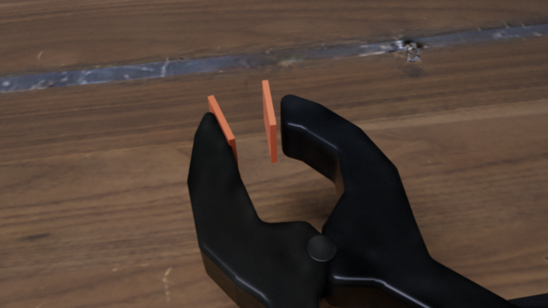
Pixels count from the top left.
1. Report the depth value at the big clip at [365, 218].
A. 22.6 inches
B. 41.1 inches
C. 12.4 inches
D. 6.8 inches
D.
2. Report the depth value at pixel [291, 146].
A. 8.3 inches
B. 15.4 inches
A.
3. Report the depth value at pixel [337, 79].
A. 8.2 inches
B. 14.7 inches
B.
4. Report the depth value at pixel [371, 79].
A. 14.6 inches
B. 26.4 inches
A.
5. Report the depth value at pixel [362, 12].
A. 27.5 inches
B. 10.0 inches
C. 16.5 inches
C.
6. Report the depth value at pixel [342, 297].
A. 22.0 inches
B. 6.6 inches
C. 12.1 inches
B.
